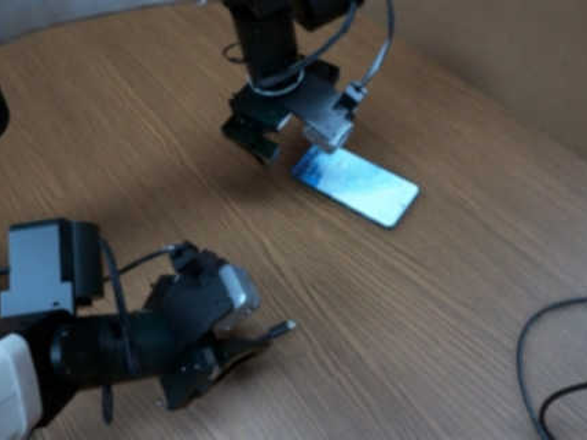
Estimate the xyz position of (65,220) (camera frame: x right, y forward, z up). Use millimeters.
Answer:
(-169, 381, 0)

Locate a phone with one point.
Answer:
[311, 171]

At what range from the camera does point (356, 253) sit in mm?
602

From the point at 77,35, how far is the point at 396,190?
62.5 centimetres

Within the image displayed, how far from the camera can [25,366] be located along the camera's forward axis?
27.5cm

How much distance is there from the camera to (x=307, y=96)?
1.747 ft

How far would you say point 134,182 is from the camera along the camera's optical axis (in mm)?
693

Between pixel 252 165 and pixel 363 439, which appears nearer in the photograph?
pixel 363 439

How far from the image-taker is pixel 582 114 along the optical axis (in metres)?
0.612

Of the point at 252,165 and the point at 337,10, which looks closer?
the point at 337,10

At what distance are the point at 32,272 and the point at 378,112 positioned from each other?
51.0 centimetres

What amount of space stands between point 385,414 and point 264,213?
278 millimetres

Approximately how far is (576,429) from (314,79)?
433mm

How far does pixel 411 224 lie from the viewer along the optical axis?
61.6 cm

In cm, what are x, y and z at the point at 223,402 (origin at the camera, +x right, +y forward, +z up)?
(-7.1, 52.2, -18.6)

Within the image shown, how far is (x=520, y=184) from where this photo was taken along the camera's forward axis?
2.079 feet

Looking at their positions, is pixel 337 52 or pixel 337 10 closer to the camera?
pixel 337 10

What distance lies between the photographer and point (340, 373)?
20.73 inches
